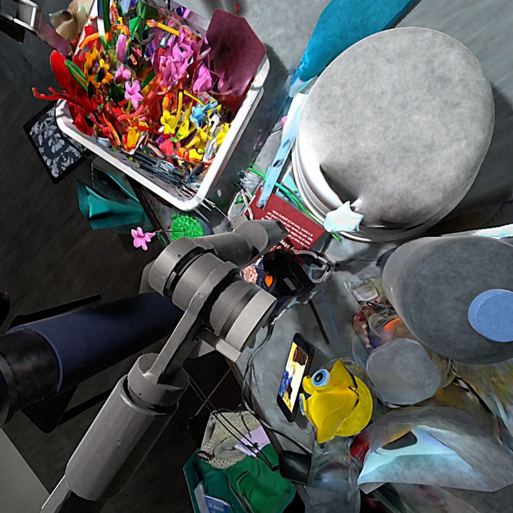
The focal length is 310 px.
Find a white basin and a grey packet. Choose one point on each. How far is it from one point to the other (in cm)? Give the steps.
White basin: pixel (432, 123), depth ≈ 43.4 cm
Grey packet: pixel (473, 452), depth ≈ 47.2 cm
Offset across the image ≈ 48.9 cm
Depth offset = 47.2 - 43.4 = 3.8 cm
Distance = sqrt(offset across the image^2 + depth offset^2) = sqrt(48.9^2 + 3.8^2) = 49.0 cm
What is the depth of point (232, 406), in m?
1.072
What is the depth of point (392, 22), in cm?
52.6
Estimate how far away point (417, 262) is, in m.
0.369
